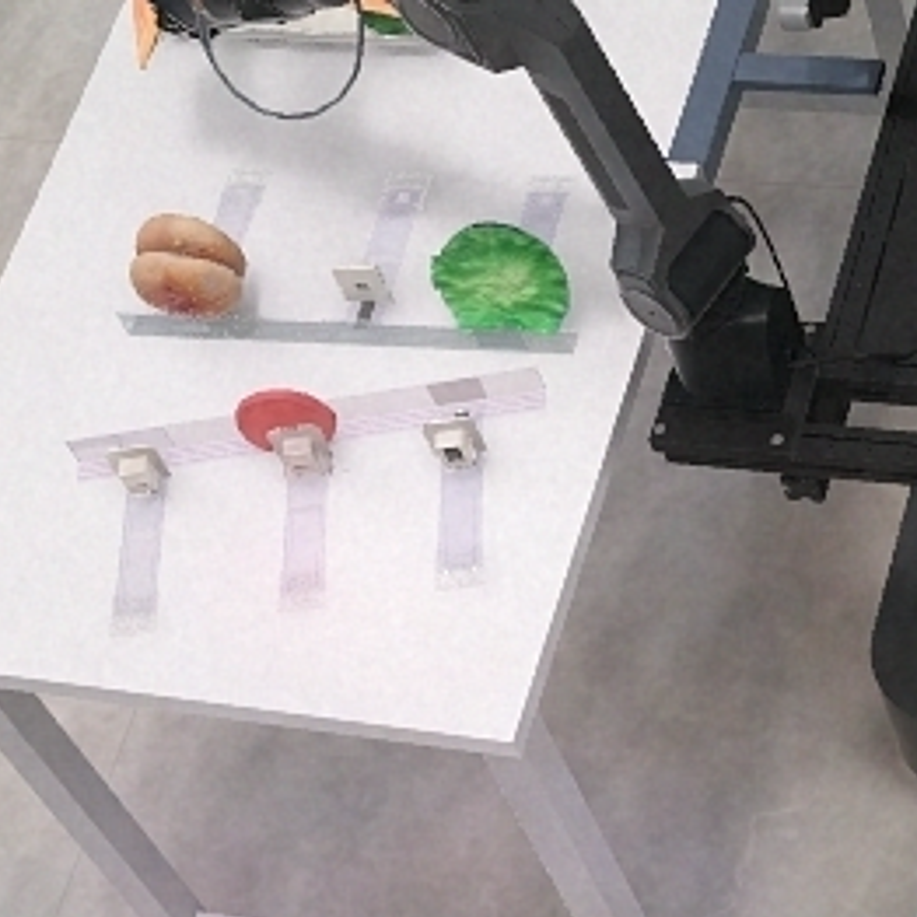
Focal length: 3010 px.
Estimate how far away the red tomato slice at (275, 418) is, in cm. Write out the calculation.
True size ~ 7.5 cm
Edge pixels: (238, 425), (328, 409)
Size in pixels = sqrt((328 - 238)**2 + (425 - 409)**2) = 91 px
Depth = focal length * true size / size in pixels = 3010 * 7.5 / 91 = 248.1 cm
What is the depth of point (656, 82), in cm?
250.5
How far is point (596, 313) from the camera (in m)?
2.39
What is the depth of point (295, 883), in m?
3.08
